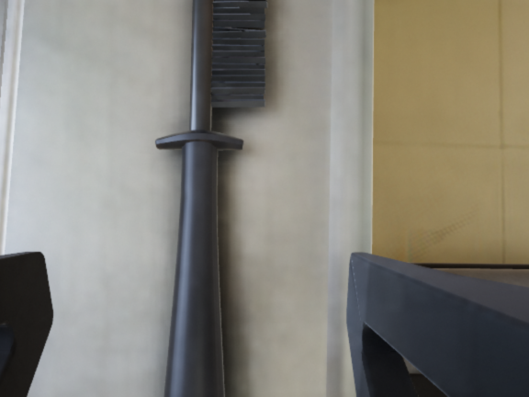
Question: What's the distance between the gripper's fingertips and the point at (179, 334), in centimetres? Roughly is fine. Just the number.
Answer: 4

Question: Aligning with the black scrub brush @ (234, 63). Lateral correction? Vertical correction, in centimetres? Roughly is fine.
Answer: 0 to the right; 3 up

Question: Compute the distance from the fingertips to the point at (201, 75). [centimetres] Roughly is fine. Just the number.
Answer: 7

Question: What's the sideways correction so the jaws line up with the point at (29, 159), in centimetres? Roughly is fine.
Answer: 5 to the left

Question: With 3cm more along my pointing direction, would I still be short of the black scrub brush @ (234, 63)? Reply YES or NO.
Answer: YES.

